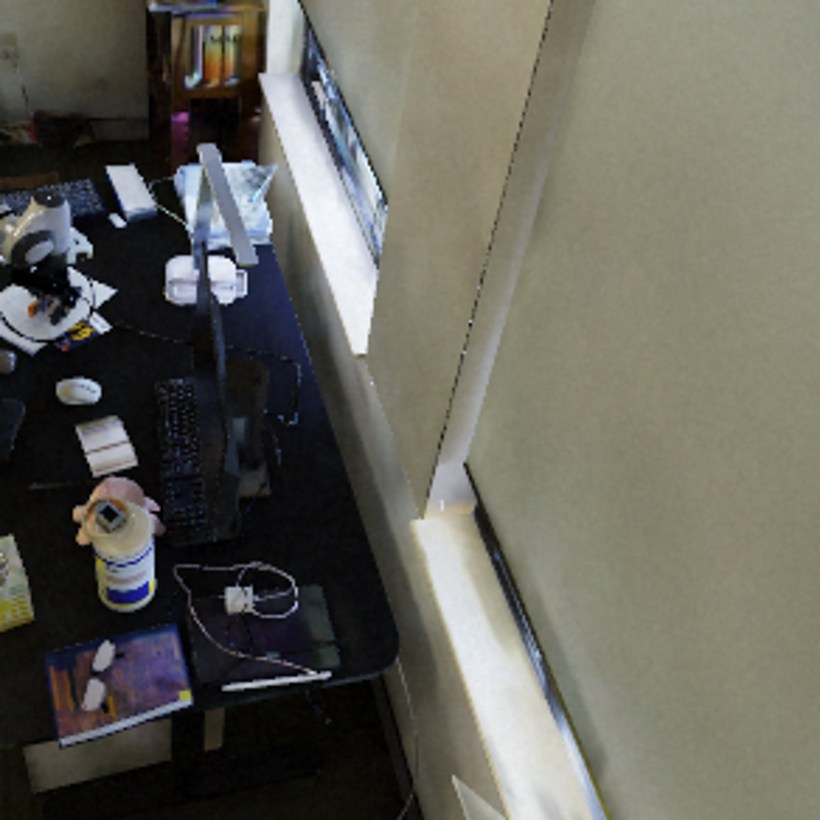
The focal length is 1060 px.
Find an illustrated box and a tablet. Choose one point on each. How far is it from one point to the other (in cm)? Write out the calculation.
Illustrated box: at (150, 655), depth ≈ 192.5 cm
Tablet: at (301, 624), depth ≈ 204.2 cm
Offset in the image plane ≈ 27.1 cm
Depth offset = 204.2 - 192.5 = 11.7 cm
Distance = √(offset in the image plane² + depth offset²) = √(27.1² + 11.7²) = 29.5 cm
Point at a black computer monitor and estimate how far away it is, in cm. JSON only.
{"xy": [223, 419], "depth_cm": 189.6}
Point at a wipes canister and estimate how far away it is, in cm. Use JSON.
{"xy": [119, 582], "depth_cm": 196.6}
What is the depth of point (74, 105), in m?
4.27
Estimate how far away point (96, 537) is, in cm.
188.2
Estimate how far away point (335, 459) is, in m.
2.36
